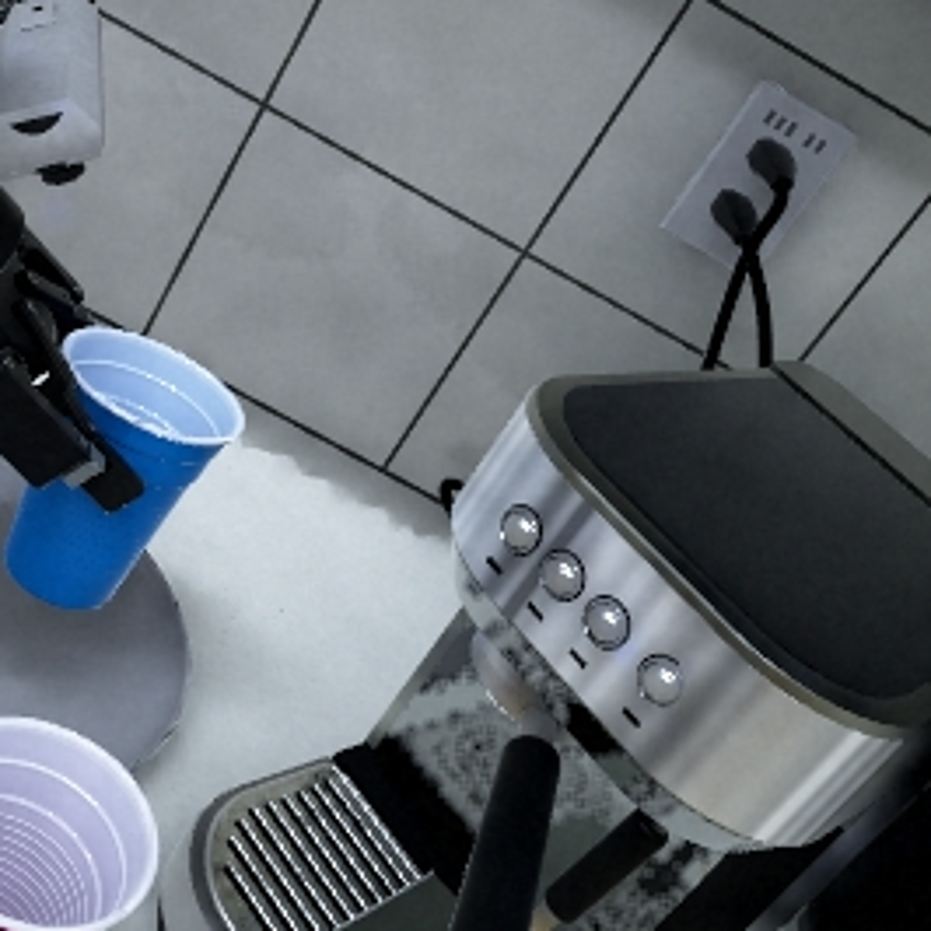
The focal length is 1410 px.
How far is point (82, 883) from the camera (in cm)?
53.0
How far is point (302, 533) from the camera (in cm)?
93.2
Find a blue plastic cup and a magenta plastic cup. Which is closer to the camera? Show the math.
Blue plastic cup: pixel (173, 393), depth: about 69.0 cm
Magenta plastic cup: pixel (43, 841), depth: about 54.0 cm
Comparison: 54.0 < 69.0
Closer: magenta plastic cup
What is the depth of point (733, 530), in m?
0.525
